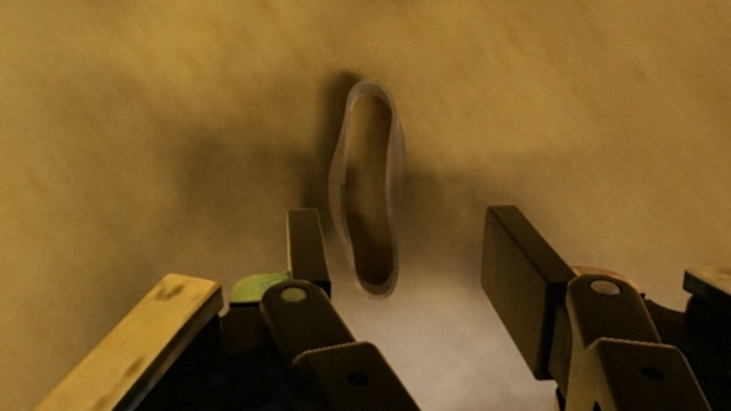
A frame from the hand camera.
**Question:** Is pixel <155, 62> left or right of the gripper, and by how much? A rough figure will do. Spell it out.
**Answer:** Left: six centimetres.

**Question:** How far forward must the end effector still travel before its fingertips draw level with the rubber band @ <338, 171>? A rough figure will do. Spell it out.
**Answer:** One centimetre.

**Question:** For this frame, decide whether the end effector is aligned with the rubber band @ <338, 171> to within 0.9 centimetres. Write 1 for yes and 0 for no.
**Answer:** 0

**Question:** In the gripper's own frame, what's the up/down move from the current aim to pixel <155, 62>? A rough figure will do. Spell it out.
**Answer:** Up: four centimetres.

**Question:** how far forward along the tool axis is pixel <155, 62> relative to the finger tips
A rough figure will do. Spell it out.
**Answer:** Three centimetres.

